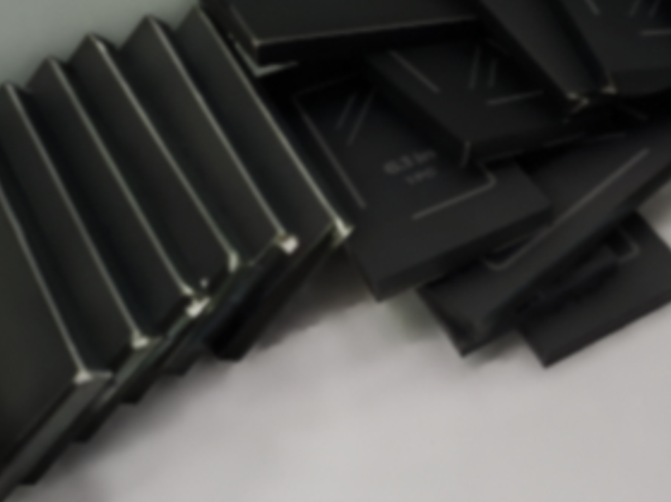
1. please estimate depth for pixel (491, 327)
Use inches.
15.5 inches.
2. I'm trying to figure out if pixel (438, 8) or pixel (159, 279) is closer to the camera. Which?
Pixel (159, 279).
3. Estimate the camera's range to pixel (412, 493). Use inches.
15.4 inches.
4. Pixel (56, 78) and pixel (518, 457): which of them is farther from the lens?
Pixel (56, 78).
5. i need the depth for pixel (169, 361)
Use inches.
17.0 inches.
